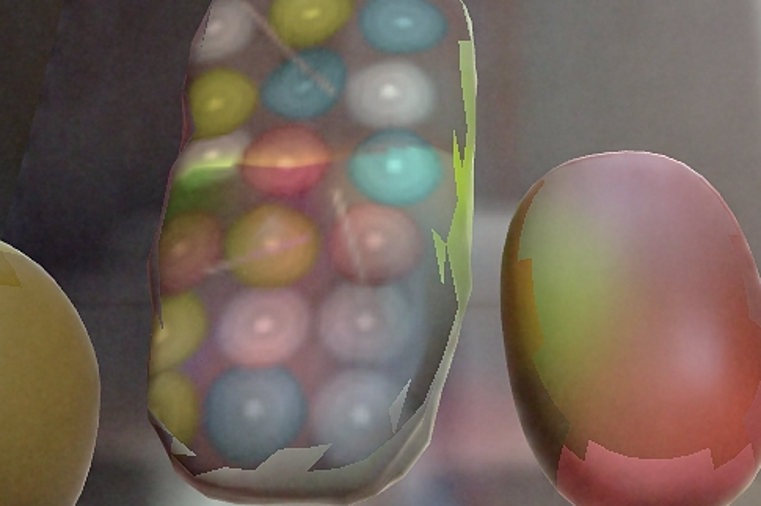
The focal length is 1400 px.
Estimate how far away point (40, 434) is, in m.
0.186
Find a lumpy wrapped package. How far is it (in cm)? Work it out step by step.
Position in the image: (344, 141)
Endpoints: (160, 215), (472, 222)
Size in pixels = √((472 - 160)² + (222 - 215)²) = 312 px
True size ≈ 4.9 cm
Distance from the camera = focal length · true size / size in pixels = 1400 · 4.9 / 312 = 22.0 cm
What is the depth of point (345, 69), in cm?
23.1
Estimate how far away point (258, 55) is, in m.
0.238
